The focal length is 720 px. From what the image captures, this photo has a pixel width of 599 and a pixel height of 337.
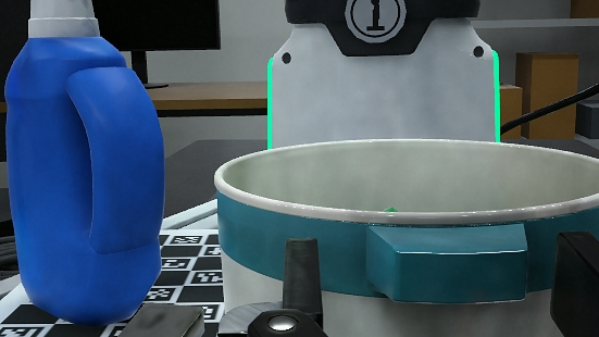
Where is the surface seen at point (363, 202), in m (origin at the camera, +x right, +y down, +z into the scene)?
(0.026, 0.014, 0.292)

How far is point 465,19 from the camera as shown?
17.56 inches

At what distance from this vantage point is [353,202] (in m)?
0.29

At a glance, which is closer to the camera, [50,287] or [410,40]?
[50,287]

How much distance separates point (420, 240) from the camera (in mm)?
159

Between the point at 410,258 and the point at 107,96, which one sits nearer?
the point at 410,258

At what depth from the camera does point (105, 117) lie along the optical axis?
0.777ft

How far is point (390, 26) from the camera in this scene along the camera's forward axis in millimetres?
412

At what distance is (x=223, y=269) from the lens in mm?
221

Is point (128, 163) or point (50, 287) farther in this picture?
point (50, 287)

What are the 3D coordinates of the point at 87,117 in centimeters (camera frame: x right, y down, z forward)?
(-6.9, -1.7, 23.7)

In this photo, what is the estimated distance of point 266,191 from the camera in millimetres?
267

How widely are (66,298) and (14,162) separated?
0.178 ft

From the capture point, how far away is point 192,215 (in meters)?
0.44

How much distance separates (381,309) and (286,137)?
293 millimetres

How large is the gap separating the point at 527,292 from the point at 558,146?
0.94 metres

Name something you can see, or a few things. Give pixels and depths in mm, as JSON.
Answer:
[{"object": "blue bottle", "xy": [115, 145], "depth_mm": 237}]

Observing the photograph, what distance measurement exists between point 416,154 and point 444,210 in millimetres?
25
